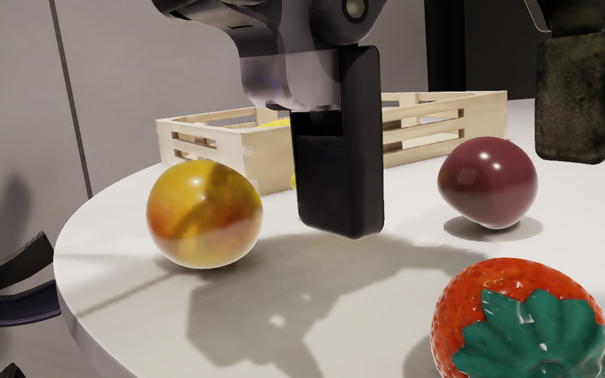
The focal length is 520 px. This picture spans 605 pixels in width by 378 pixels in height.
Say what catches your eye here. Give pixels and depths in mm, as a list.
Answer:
- purple plum (503,181): 264 mm
- orange fruit (224,229): 254 mm

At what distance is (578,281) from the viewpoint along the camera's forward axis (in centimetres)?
21.9

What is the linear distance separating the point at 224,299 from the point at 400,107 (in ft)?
0.993

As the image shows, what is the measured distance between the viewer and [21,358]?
1.238m

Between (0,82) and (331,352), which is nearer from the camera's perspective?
(331,352)

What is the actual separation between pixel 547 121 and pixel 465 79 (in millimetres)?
1559

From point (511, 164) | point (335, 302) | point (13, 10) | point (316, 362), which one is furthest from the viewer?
point (13, 10)

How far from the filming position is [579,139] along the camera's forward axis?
15.5 centimetres

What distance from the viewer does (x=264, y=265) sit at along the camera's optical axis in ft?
0.896

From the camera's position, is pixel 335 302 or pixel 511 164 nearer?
pixel 335 302

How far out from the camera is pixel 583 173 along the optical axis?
394 millimetres

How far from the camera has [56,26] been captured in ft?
3.781

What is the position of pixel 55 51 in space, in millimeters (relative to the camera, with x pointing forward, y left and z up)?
(1158, 548, 306)

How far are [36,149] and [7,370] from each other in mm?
1088

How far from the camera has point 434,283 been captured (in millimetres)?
231

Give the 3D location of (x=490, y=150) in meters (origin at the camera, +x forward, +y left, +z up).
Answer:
(0.270, -0.097, 0.020)

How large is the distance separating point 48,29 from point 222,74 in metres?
0.399

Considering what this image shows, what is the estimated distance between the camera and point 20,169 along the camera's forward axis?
3.838ft
